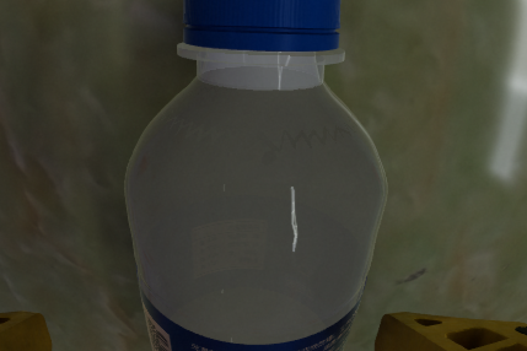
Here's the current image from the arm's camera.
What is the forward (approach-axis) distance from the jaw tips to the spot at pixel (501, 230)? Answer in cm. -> 2.5
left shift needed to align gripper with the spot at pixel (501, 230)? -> Nope.
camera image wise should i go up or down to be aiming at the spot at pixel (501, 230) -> up
